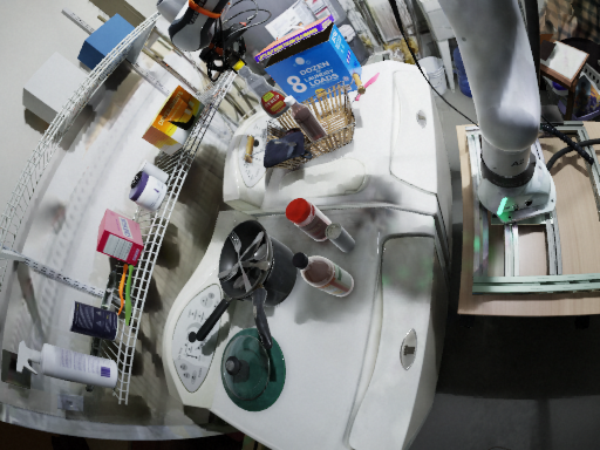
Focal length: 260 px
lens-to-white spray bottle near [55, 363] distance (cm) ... 34.7
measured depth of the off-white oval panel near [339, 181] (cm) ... 74.1
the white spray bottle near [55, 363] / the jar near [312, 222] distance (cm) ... 71.8
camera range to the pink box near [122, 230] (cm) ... 60.3
